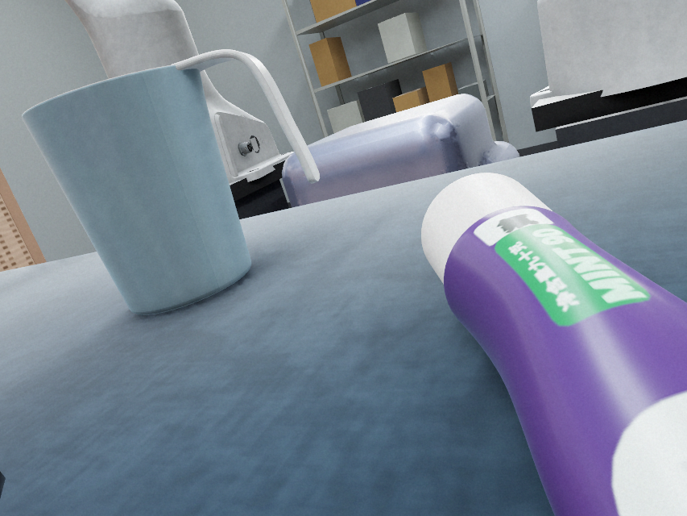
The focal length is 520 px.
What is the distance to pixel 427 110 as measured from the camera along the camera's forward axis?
54.2cm

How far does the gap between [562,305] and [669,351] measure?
1.5 cm

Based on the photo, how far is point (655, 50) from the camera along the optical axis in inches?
14.01

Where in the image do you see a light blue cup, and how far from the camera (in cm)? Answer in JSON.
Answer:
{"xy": [174, 174], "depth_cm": 22.5}

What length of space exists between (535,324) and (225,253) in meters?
0.190

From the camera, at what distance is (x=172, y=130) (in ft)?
0.732

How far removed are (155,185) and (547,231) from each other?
175mm

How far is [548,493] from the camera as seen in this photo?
2.53 inches

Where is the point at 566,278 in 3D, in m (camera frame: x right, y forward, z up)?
(0.033, 0.079, -0.003)

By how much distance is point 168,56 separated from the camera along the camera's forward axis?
0.581 m

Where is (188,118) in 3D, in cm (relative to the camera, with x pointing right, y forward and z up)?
(-6.9, 22.9, 6.2)

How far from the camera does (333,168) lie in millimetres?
554

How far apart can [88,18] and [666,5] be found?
55.2 cm

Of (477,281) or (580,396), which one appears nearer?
(580,396)

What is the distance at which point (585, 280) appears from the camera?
0.077 m

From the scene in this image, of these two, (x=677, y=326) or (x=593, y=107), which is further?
(x=593, y=107)

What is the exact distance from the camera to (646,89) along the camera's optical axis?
0.370 m
